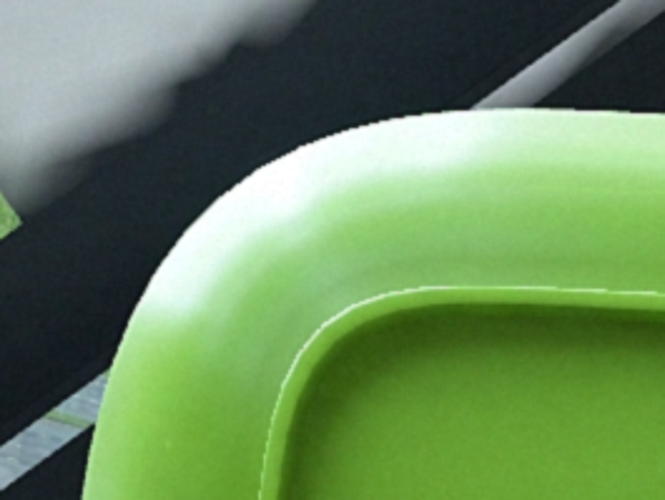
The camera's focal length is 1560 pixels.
Seen from the camera, point (166, 370) lies at a depth of 12.3 centimeters.
Seen from the camera, point (513, 250) lies at a depth of 11.6 centimeters.
Seen from the camera, point (523, 385) lies at a depth of 11.2 centimeters.
Seen from the camera, point (387, 395) lies at a depth of 11.3 centimeters.
Seen from the camera, point (199, 325) lies at a depth of 12.2 centimeters.
Seen from the camera, point (365, 292) lies at a depth of 11.6 centimeters.
